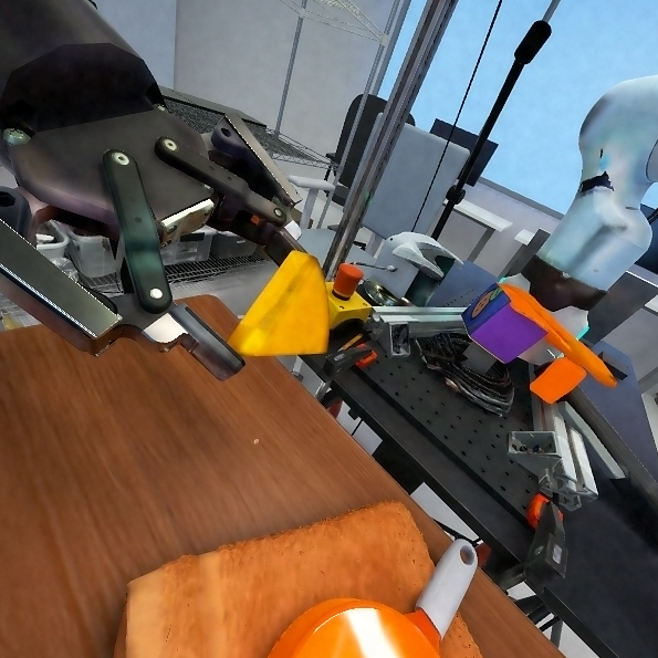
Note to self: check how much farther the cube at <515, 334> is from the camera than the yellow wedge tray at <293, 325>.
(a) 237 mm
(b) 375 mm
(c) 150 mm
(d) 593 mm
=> (a)
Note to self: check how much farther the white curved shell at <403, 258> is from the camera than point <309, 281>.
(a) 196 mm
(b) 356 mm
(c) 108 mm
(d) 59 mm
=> (b)
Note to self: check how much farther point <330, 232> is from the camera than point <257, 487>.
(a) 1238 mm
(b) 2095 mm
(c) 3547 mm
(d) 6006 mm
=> (a)
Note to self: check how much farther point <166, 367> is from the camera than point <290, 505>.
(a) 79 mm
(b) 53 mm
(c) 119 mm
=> (b)
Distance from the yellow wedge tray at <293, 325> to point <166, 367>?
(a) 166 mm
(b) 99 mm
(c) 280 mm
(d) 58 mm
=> (a)
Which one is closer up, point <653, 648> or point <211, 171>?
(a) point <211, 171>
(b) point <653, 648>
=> (a)
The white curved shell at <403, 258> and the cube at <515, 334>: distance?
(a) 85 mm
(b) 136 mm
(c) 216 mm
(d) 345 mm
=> (c)
